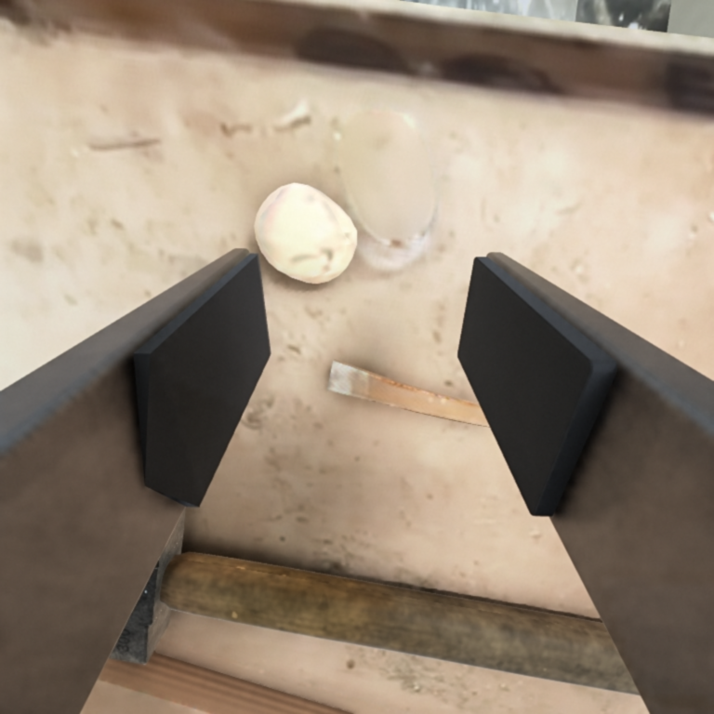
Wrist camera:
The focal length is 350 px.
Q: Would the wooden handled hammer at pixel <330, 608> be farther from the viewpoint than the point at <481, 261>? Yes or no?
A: yes
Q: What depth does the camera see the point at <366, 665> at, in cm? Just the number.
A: 18.0
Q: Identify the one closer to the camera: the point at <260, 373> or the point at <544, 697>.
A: point at <260, 373>
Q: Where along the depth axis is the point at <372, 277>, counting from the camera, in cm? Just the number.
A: 14.5
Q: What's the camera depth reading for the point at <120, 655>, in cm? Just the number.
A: 15.5
